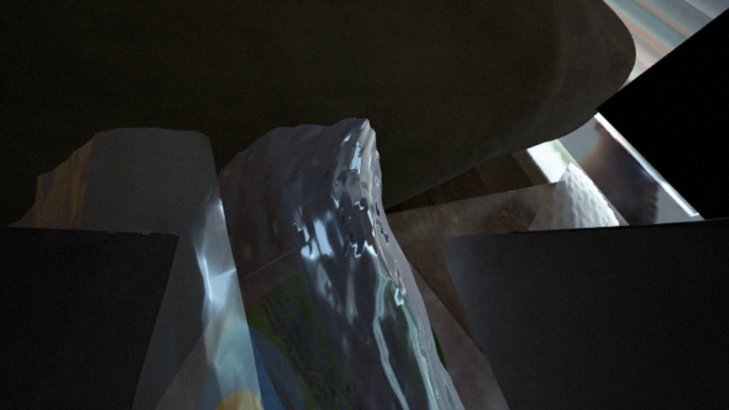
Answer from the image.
1. Please tell me the depth of pixel [476, 125] as seen from the camera. (Unit: m)
about 0.124 m
2. Is the arm lined up on pixel [230, 12], give or take 0.03 m? Yes or no?
no
3. Which side would I find pixel [476, 125] on relative to my fingers, left or right?
right
4. Does the end effector need a leftward or rightward shift to align with pixel [216, 50]?
left
5. What distance separates pixel [216, 50] from the camera in m?
about 0.062 m
6. Ignoring left-right and up-down, how far ahead of the fingers along the gripper's pointing direction is pixel [230, 12] in m?
about 0.017 m
